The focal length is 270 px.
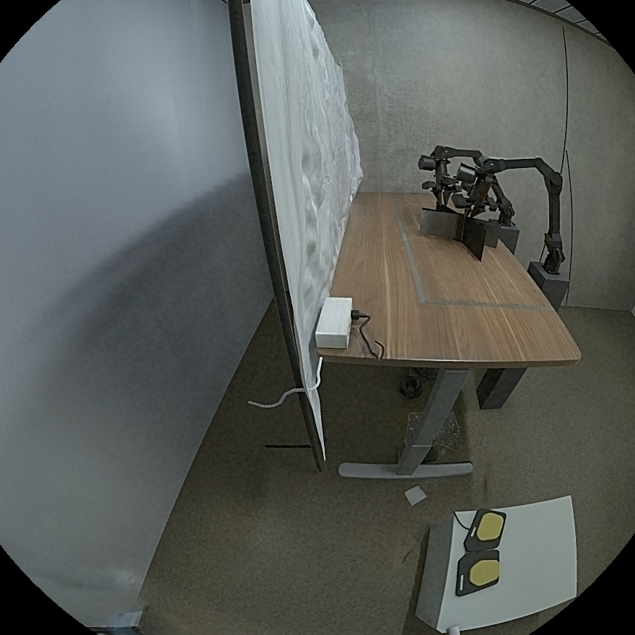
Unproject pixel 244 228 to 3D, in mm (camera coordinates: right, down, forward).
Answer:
(-492, -596, 1715)

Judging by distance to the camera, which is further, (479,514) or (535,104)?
(535,104)

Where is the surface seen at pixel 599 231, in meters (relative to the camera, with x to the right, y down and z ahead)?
(2.391, -0.678, 1.324)

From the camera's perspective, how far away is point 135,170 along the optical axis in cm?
75.6

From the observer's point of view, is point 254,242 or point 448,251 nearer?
point 448,251

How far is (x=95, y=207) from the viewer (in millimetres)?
625

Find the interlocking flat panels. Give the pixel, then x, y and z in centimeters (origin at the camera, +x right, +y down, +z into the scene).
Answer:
[483, 230], at (59.4, -30.3, 81.4)

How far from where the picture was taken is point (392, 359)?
0.581 meters

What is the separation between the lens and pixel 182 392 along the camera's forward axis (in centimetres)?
117.6

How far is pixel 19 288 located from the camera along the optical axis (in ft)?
1.313

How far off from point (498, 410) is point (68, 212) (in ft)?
6.977

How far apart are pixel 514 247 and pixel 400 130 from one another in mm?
999

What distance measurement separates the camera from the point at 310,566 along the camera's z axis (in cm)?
81.4

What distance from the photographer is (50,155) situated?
40.1 centimetres

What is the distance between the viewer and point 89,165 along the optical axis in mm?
551

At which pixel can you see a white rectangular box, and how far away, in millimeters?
[463, 567], 521 millimeters

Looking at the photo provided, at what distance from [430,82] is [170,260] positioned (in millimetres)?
1807

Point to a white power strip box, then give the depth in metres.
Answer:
[328, 328], 0.606 metres

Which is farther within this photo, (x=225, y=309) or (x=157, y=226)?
(x=225, y=309)

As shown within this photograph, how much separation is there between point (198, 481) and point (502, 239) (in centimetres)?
202.0
